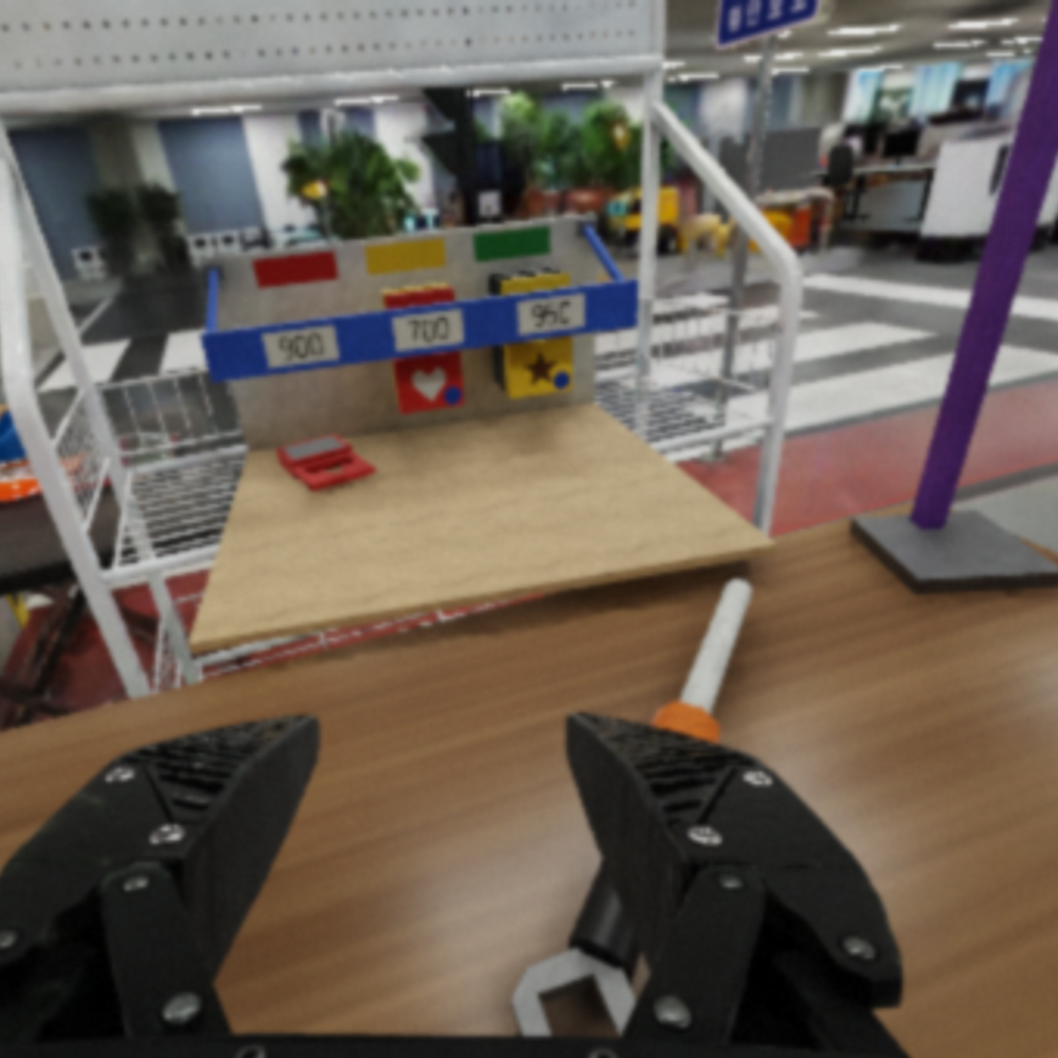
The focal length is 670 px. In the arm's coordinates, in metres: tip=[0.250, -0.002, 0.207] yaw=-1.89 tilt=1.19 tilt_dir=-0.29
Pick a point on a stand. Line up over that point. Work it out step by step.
Stand: pixel (1000, 564)
Spot straight below the gripper: (480, 1003)
Offset right in the picture ≈ 0.352 m
Offset up in the picture ≈ 0.245 m
Picture right, in the arm's axes = (cos(yaw), sin(yaw)) = (cos(-1.89), sin(-1.89)) = (-0.314, -0.949)
Picture up, in the arm's axes = (-sin(yaw), cos(yaw)) = (0.949, -0.314)
Move = offset right × picture right + offset up × picture up = 0.352 × (-0.314, -0.949) + 0.245 × (0.949, -0.314) = (0.122, -0.411) m
Target = tip + move = (0.250, -0.002) + (0.122, -0.411) = (0.372, -0.413) m
Distance to move = √(0.122² + (-0.411)²) = 0.429 m
Lined up already (within 0.02 m)? 0.429 ≥ 0.02, so no
